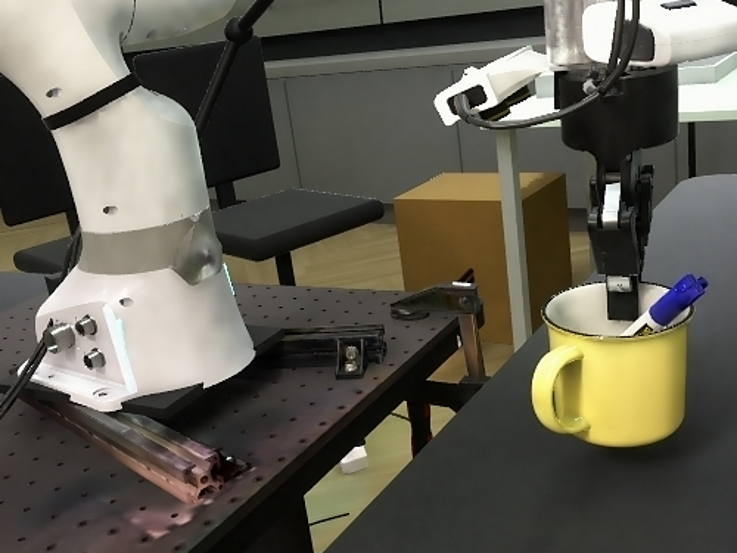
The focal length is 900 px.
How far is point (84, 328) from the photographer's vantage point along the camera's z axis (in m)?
0.737

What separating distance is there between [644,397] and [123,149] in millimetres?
421

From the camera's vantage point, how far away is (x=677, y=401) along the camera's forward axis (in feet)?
1.943

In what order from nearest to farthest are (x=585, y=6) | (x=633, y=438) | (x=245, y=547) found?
(x=585, y=6)
(x=633, y=438)
(x=245, y=547)

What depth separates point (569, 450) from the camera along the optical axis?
2.151ft

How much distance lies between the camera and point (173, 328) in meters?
0.738

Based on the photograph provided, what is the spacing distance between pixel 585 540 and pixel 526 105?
1973mm

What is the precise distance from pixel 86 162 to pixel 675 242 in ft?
2.278

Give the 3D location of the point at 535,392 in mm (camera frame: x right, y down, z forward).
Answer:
(106, 74, 572)

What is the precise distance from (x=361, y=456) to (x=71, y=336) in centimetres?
143.9

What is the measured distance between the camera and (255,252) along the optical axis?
2.435 m

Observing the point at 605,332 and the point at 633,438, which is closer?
the point at 633,438

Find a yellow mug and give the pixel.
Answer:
(627, 412)

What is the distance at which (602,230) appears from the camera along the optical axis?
56.8cm

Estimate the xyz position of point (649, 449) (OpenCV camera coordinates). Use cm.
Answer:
(20.0, 12.3, 64.3)

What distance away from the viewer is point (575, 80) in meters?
0.576

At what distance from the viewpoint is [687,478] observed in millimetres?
602

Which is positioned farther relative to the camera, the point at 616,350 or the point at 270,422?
the point at 270,422
